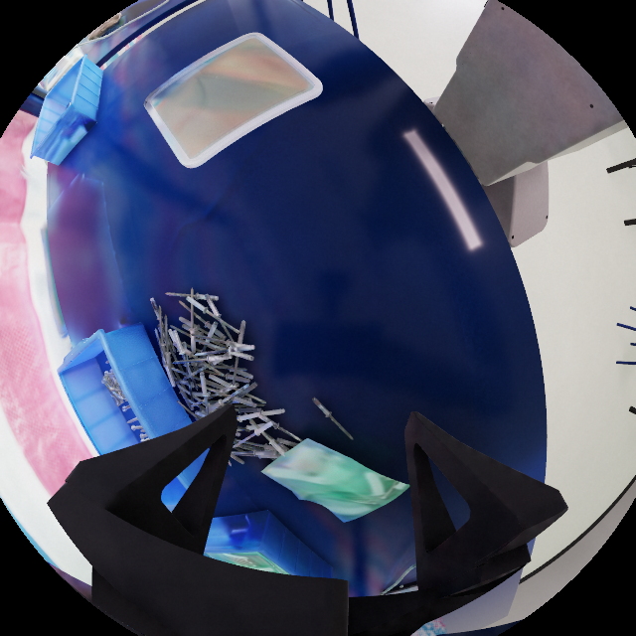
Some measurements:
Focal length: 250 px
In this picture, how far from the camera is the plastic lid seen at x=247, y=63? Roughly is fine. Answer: 5 inches
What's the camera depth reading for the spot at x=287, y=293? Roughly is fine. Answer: 6 inches
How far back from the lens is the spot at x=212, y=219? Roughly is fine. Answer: 6 inches
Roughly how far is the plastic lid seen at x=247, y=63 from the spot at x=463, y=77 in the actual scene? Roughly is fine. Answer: 11 inches
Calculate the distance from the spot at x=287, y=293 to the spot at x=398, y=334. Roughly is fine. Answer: 3 inches
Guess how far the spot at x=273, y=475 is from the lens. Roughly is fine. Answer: 7 inches
